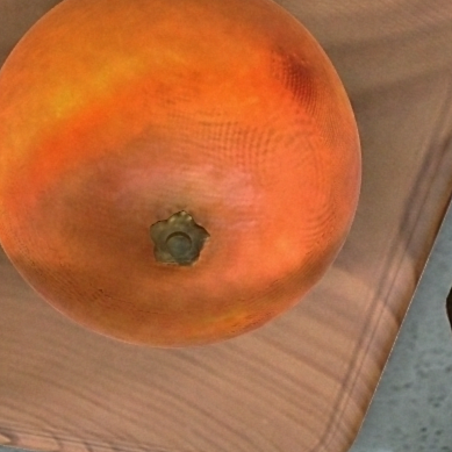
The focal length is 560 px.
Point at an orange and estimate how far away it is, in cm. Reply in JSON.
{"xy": [107, 128], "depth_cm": 7.9}
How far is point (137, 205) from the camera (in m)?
0.082
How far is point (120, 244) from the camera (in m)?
0.085
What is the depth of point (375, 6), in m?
0.143
